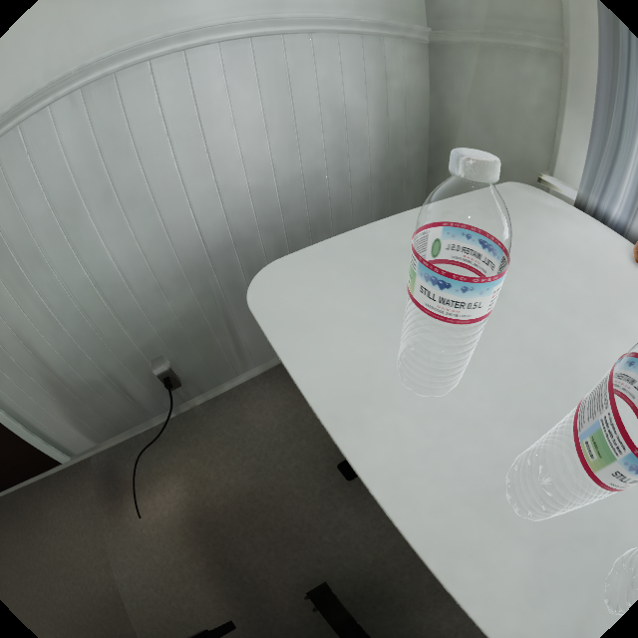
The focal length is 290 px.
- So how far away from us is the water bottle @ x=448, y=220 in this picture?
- 13.4 centimetres
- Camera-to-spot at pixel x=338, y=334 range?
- 30.5 centimetres
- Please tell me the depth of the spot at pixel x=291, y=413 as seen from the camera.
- 104.5 centimetres
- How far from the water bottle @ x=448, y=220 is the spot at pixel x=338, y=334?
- 18.9 centimetres
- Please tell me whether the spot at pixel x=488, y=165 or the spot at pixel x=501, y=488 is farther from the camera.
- the spot at pixel x=501, y=488
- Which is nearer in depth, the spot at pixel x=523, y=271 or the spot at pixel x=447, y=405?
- the spot at pixel x=447, y=405
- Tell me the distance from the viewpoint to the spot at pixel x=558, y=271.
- 34.1 centimetres
